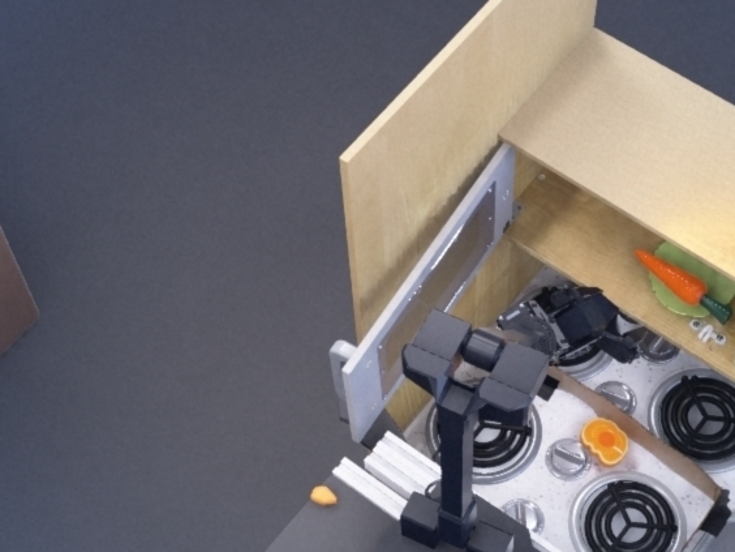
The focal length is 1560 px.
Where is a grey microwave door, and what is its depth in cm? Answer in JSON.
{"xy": [409, 308], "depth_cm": 152.1}
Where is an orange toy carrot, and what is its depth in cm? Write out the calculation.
Pixel: (662, 269)
Endpoints: (638, 250), (729, 319)
Apparent size = √((729 − 638)² + (319 − 250)²) = 114 px
Physical size ≈ 12.5 cm
Depth = focal length × physical size ÷ apparent size = 1560 × 12.5 ÷ 114 = 171.1 cm
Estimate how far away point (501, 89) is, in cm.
151.3
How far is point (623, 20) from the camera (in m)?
2.98
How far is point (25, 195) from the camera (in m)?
2.79
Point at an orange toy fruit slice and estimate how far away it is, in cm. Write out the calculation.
Pixel: (604, 445)
Endpoints: (586, 422), (622, 459)
Apparent size = √((622 − 586)² + (459 − 422)²) = 52 px
Physical size ≈ 6.0 cm
Depth = focal length × physical size ÷ apparent size = 1560 × 6.0 ÷ 52 = 180.0 cm
